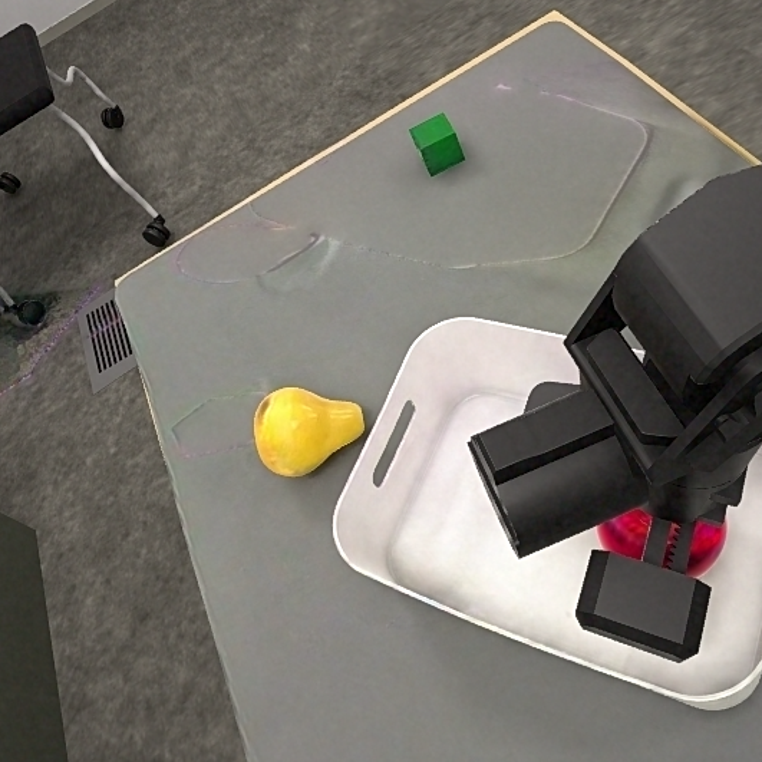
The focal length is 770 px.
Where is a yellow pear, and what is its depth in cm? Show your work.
Pixel: (284, 449)
Opposite edges: (259, 455), (335, 400)
Span in the image = sqrt((335 - 259)^2 + (455 - 400)^2) = 94 px
True span ≈ 7.8 cm
Distance = focal length * true span / span in the image = 770 * 7.8 / 94 = 63.9 cm
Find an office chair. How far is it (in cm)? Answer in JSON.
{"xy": [7, 109], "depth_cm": 194.5}
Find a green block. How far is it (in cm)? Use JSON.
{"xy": [429, 144], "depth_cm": 80.6}
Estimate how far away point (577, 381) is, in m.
0.591
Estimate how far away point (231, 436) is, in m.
0.734
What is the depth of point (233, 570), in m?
0.654
